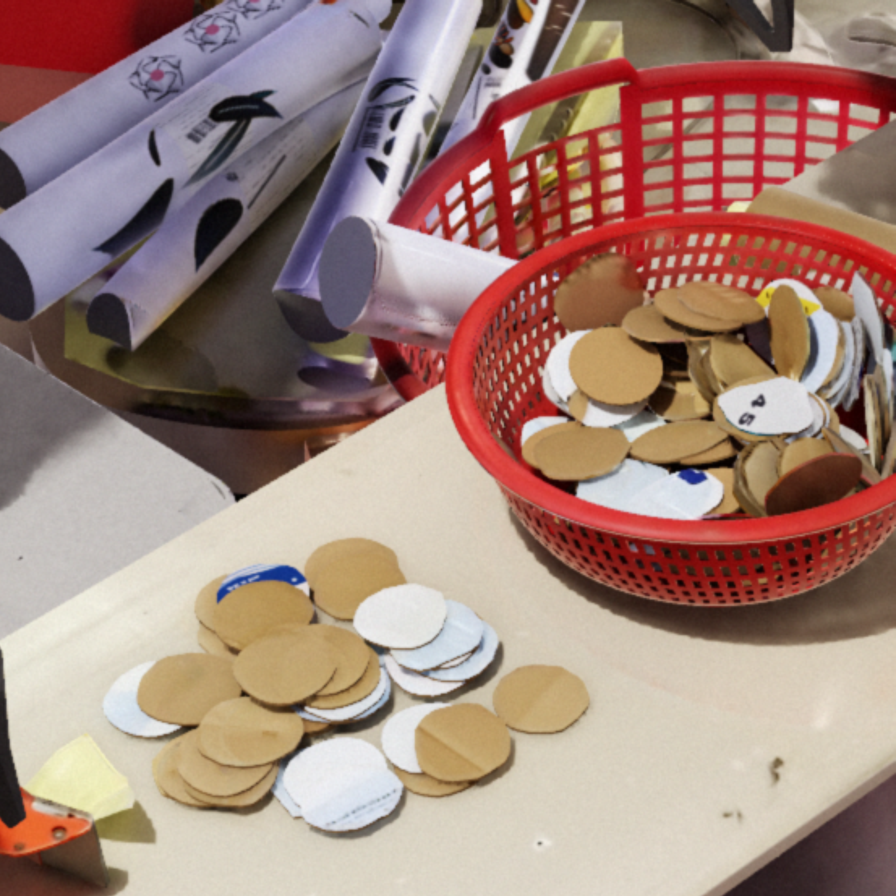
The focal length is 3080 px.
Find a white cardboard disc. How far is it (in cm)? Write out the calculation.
Location: (354, 806)
Edges: (302, 797), (399, 797)
Apparent size = 399 - 302 = 97 px
True size: about 5.0 cm
Depth = focal length * true size / apparent size = 3080 * 5.0 / 97 = 158.8 cm
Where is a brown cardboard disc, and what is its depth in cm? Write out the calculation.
Location: (551, 705)
Edges: (492, 699), (589, 699)
Apparent size = 589 - 492 = 97 px
True size: about 5.2 cm
Depth = focal length * true size / apparent size = 3080 * 5.2 / 97 = 165.1 cm
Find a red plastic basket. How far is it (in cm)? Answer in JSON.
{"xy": [488, 456], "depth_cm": 165.6}
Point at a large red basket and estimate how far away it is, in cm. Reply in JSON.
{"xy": [430, 180], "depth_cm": 218.7}
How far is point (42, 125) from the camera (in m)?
2.501
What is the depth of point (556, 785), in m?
1.601
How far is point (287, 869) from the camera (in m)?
1.572
